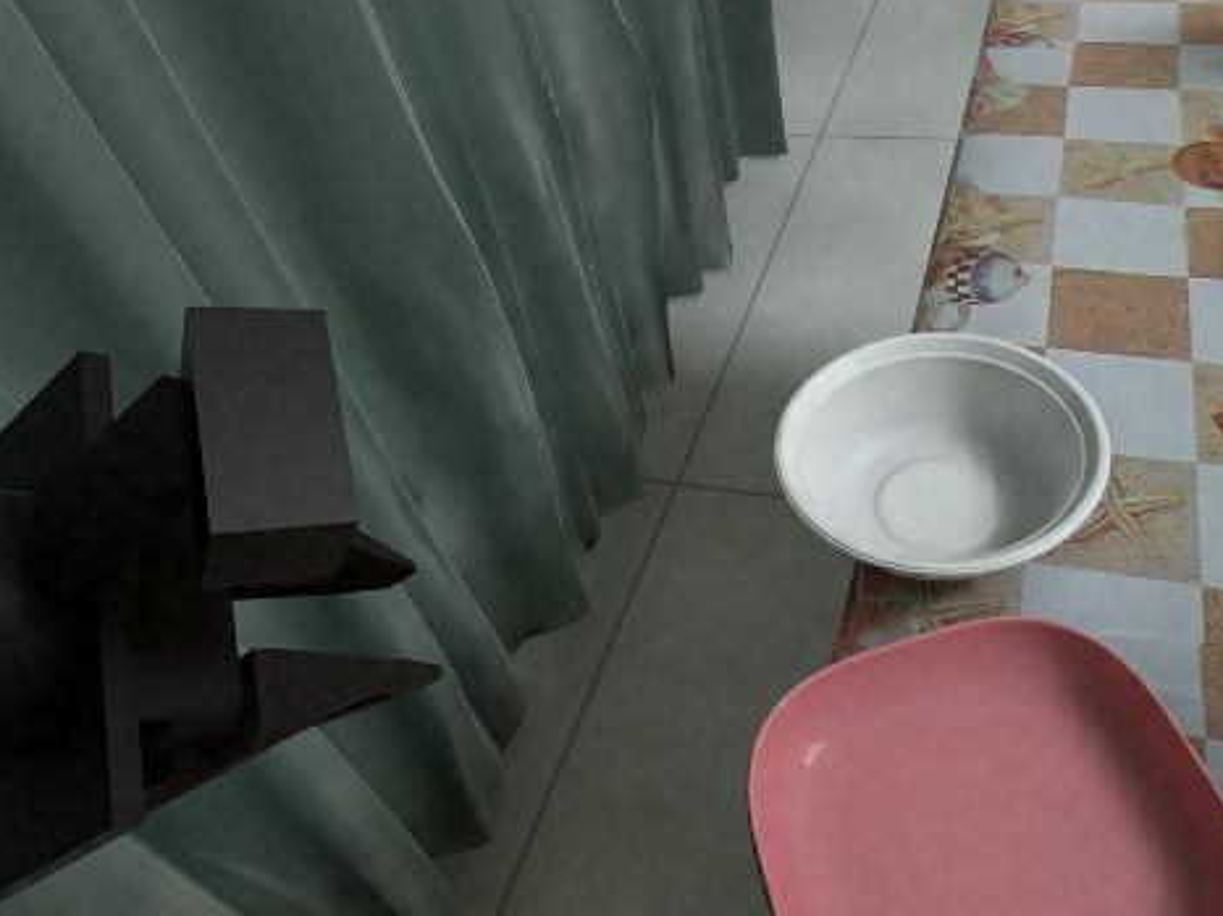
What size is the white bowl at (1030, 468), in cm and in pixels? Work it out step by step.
Physical size ≈ 13.5 cm
Opposite edges: (774, 456), (1109, 456)
Size in the image = 1109 − 774 = 335 px
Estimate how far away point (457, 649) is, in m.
0.862
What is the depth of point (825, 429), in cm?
45.4
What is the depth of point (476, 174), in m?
0.815
